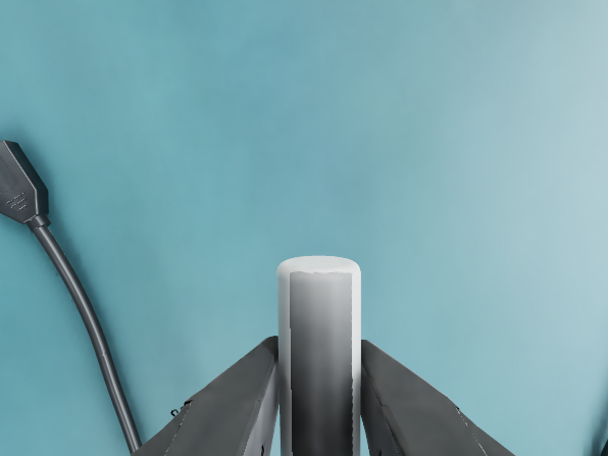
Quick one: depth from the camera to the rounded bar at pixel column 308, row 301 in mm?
About 80 mm.
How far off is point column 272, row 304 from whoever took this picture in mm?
About 186 mm.
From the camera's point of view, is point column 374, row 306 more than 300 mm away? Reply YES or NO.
NO.
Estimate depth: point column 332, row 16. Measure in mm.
About 177 mm.
